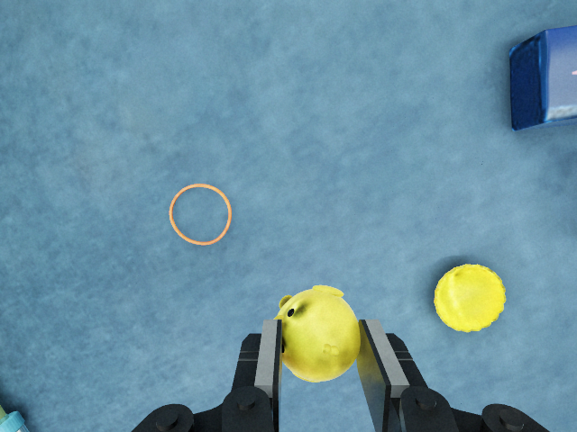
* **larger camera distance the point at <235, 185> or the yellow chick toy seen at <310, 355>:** the point at <235, 185>
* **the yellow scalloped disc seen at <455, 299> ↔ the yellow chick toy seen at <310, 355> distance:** 19 cm
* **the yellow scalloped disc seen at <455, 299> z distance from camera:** 27 cm
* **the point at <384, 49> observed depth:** 24 cm
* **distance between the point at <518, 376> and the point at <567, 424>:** 6 cm
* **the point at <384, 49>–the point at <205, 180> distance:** 16 cm
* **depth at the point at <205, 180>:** 26 cm
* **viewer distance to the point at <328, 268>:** 27 cm
